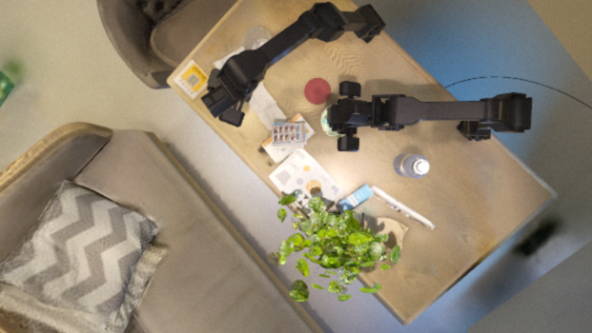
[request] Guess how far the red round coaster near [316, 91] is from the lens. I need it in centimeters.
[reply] It's 116.5 cm away.
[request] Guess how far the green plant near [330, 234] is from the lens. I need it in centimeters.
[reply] It's 96.7 cm away.
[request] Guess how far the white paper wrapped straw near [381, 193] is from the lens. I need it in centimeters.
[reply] It's 115.7 cm away.
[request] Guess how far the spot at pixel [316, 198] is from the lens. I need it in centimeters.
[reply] It's 101.2 cm away.
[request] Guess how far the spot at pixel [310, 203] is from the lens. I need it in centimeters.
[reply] It's 101.1 cm away.
